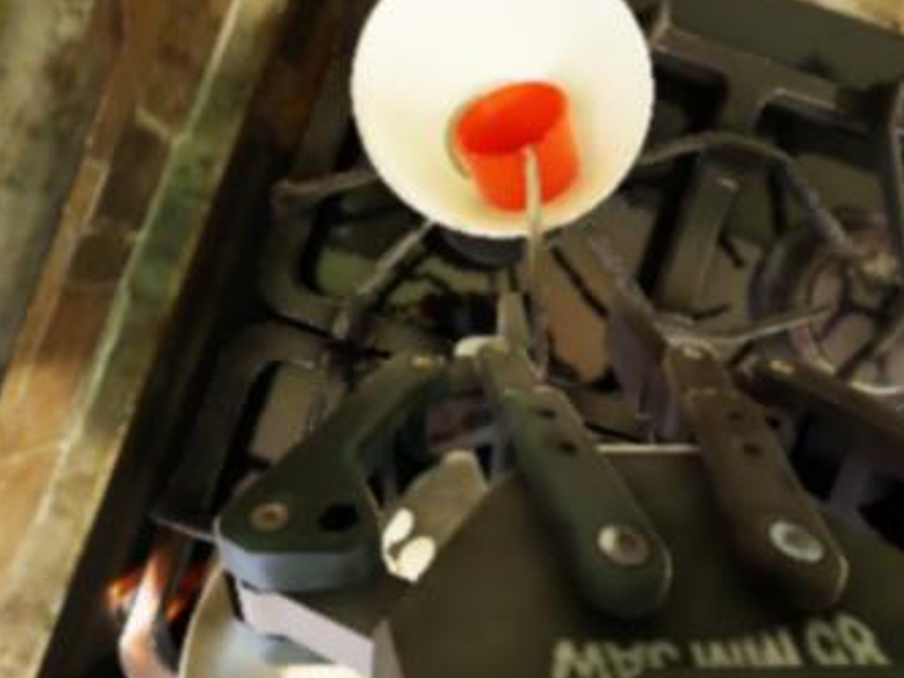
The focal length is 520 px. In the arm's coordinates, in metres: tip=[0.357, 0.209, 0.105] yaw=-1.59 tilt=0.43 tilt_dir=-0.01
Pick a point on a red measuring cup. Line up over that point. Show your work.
Red measuring cup: pixel (538, 164)
Where the gripper would land: (516, 312)
Gap right in the image ≈ -0.002 m
Gap up in the image ≈ 0.062 m
Image right, in the arm's axes = (cos(yaw), sin(yaw)) = (cos(-1.59), sin(-1.59)) = (-0.019, -1.000)
Image up, in the arm's axes = (-sin(yaw), cos(yaw)) = (1.000, -0.019)
Move = gap right × image right + gap up × image up = -0.002 × (-0.019, -1.000) + 0.062 × (1.000, -0.019) = (0.062, 0.001) m
Target = tip + move = (0.357, 0.209) + (0.062, 0.001) = (0.419, 0.210) m
Length of the move = √(0.062² + 0.001²) = 0.062 m
Lined up already (within 0.02 m)? 0.062 ≥ 0.02, so no
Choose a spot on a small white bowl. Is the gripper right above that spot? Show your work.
Small white bowl: pixel (419, 96)
Where the gripper would land: (516, 312)
Gap right in the image ≈ -0.054 m
Gap up in the image ≈ 0.101 m
Image right, in the arm's axes = (cos(yaw), sin(yaw)) = (cos(-1.59), sin(-1.59)) = (-0.019, -1.000)
Image up, in the arm's axes = (-sin(yaw), cos(yaw)) = (1.000, -0.019)
Move = gap right × image right + gap up × image up = -0.054 × (-0.019, -1.000) + 0.101 × (1.000, -0.019) = (0.102, 0.052) m
Target = tip + move = (0.357, 0.209) + (0.102, 0.052) = (0.459, 0.261) m
Length of the move = √(0.102² + 0.052²) = 0.114 m
Lined up (within 0.02 m)? 0.114 ≥ 0.02, so no
